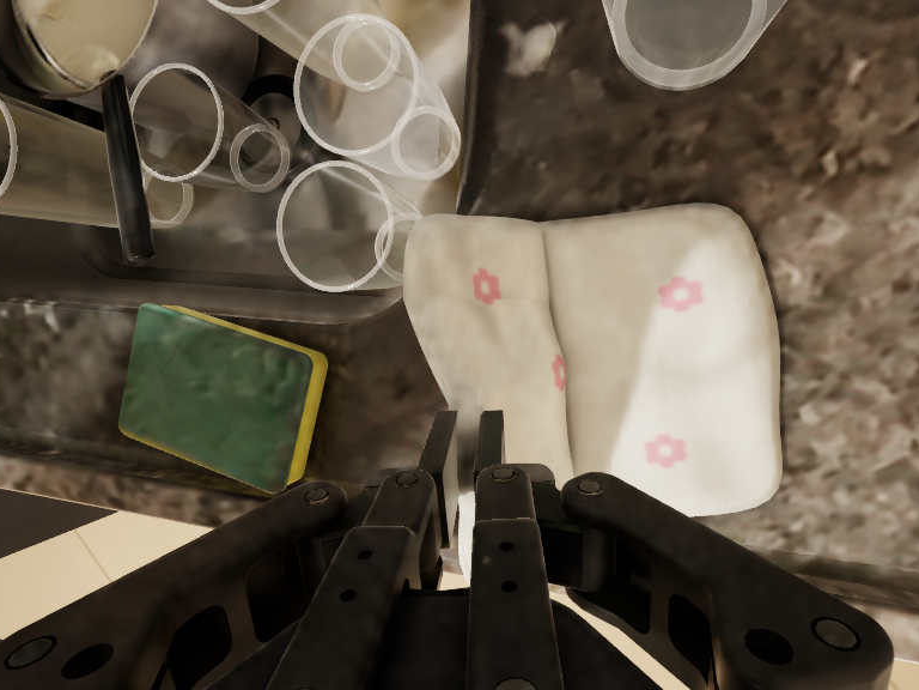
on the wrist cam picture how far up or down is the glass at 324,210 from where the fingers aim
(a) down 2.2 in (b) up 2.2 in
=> (b)
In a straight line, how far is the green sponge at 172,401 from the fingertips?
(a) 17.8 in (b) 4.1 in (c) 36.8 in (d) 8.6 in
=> (d)
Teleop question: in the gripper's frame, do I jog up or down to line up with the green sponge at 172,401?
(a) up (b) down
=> (b)
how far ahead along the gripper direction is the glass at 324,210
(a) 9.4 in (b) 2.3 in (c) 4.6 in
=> (a)
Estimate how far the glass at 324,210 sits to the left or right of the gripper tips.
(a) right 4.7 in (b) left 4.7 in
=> (b)
